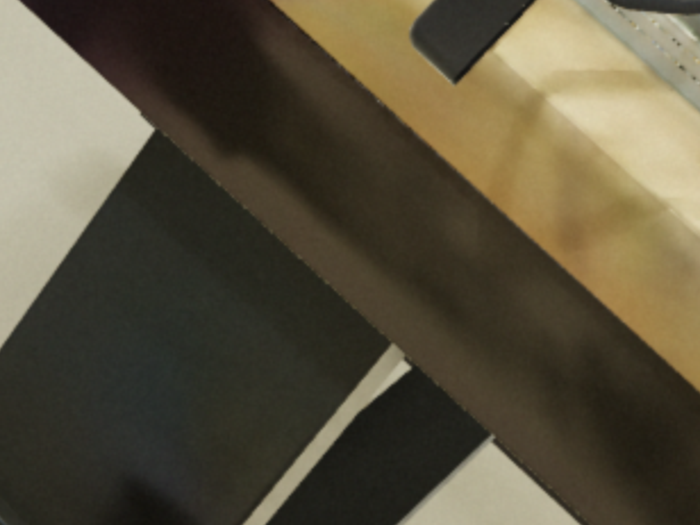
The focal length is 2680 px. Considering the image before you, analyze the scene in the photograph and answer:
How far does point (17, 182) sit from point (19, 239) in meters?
0.062

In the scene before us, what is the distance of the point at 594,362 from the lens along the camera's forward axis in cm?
66.0

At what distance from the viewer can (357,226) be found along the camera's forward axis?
0.677m

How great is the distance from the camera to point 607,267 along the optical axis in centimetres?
64.5

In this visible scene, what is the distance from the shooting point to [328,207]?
2.227 ft

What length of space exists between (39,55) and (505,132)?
1456 mm

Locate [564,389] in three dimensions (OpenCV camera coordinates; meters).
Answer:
(0.053, 0.032, 0.666)

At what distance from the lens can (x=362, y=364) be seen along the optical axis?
0.709 metres

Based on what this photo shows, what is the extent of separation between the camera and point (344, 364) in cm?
71.1

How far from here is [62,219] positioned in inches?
76.29

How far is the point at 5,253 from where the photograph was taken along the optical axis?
6.144 feet

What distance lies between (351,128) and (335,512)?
86.6 cm

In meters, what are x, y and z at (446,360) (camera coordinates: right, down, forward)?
(0.024, 0.025, 0.678)

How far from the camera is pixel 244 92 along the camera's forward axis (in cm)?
67.8

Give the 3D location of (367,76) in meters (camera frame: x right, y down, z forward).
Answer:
(0.004, -0.046, 0.658)
